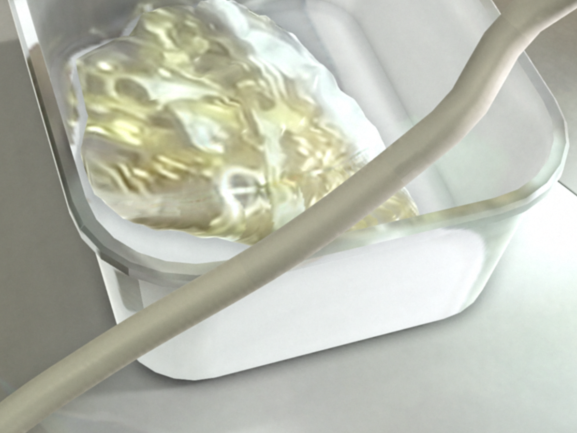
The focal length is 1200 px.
Point (x=243, y=42) has a depth from the camera of 14.4 inches.
The distance separating point (x=434, y=301) and point (x=277, y=165) is roughly 2.2 inches.
In this image, the depth of point (x=356, y=401) is roughly 12.2 inches.
